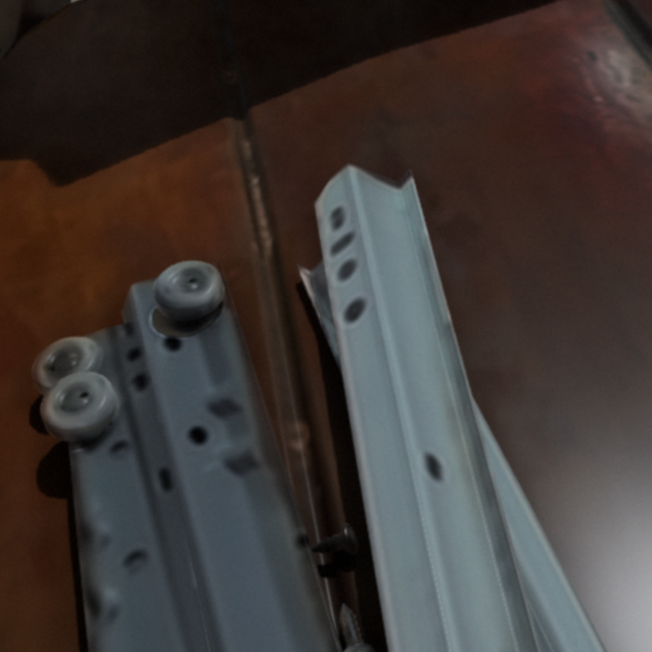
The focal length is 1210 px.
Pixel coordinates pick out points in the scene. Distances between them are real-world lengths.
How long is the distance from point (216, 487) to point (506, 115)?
0.524 ft

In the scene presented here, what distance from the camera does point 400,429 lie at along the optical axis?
0.25 m

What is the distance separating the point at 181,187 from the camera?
36.3cm

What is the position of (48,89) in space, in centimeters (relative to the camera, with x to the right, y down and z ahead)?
(-9.7, -8.2, 41.6)

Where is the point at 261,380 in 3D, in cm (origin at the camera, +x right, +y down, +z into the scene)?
(-1.6, 1.3, 30.1)

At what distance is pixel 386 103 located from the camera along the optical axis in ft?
1.24

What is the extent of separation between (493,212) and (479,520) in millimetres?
115

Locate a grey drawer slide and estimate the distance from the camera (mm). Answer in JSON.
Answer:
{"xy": [148, 580], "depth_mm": 252}

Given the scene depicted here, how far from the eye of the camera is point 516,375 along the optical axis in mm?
290

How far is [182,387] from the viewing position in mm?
289

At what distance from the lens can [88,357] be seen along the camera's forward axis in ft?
0.98

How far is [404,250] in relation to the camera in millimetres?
299

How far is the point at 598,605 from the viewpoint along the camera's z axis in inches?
9.61

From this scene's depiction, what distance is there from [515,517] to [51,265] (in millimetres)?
159

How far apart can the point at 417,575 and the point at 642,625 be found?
0.05 m
